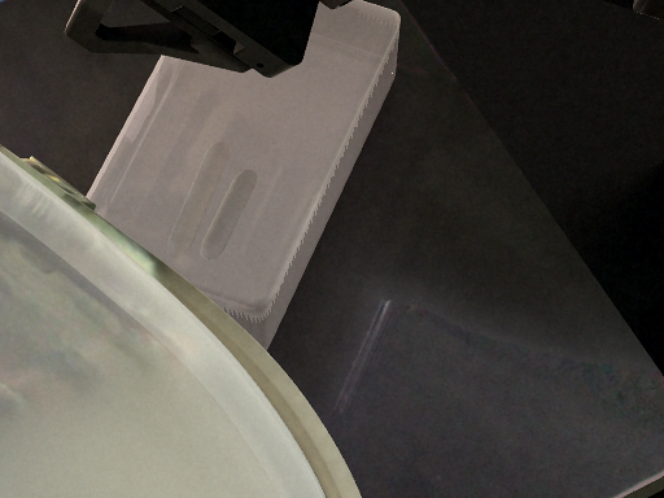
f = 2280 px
Operator: Pixel <529, 151> or pixel <214, 14>: which one is farther away from the camera? Answer in JSON.
Robot: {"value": "pixel <529, 151>"}
Operator: How far is pixel <529, 151> to pixel <103, 7> in m? Answer in JSON.
Robot: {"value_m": 0.78}
Operator: What's the camera's distance to pixel <103, 7> in m? Answer in JSON.
Robot: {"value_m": 0.80}
Operator: Estimate the distance between the camera and pixel <610, 217>. (in m) Answer in JSON.
Robot: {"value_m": 1.52}
Operator: Depth estimate for pixel <649, 313>, please. (in m) Answer in JSON.
Robot: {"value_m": 1.49}
Operator: Please verify whether the lens is less than 1.1 m from pixel <649, 126>. Answer in JSON.
Robot: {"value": false}
Operator: How far is pixel <564, 62> from where the picture was taken in m? Answer in JSON.
Robot: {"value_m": 1.58}
